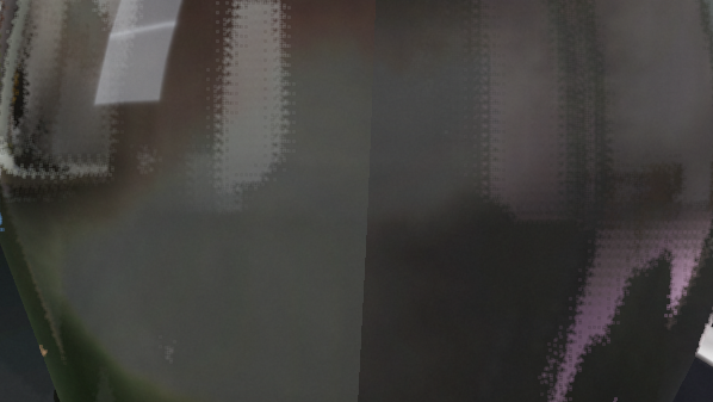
<question>Estimate the distance from the camera to the spot at (x=421, y=185).
[A] 60 mm
[B] 39 mm</question>
<answer>B</answer>
<question>Please tell me the depth of the spot at (x=618, y=36) as seen from the camera.
[A] 59 mm
[B] 37 mm</question>
<answer>B</answer>
<question>How far does the spot at (x=246, y=49) lie from the point of view of this shot?
[A] 36 mm
[B] 19 mm</question>
<answer>A</answer>
<question>What's the distance to the spot at (x=370, y=211) from the camera position?
[A] 40 mm
[B] 28 mm
[C] 79 mm
[D] 56 mm</question>
<answer>A</answer>
<question>Please tell me the depth of the spot at (x=614, y=387) as seen from the camera.
[A] 50 mm
[B] 6 mm
[C] 25 mm
[D] 12 mm</question>
<answer>A</answer>
<question>What is the distance between the camera and the spot at (x=39, y=328)?
[A] 25 mm
[B] 51 mm
[C] 219 mm
[D] 105 mm</question>
<answer>B</answer>
<question>How far is the spot at (x=614, y=387) to the spot at (x=193, y=193)?
[A] 12 mm
[B] 7 mm
[C] 22 mm
[D] 38 mm</question>
<answer>D</answer>
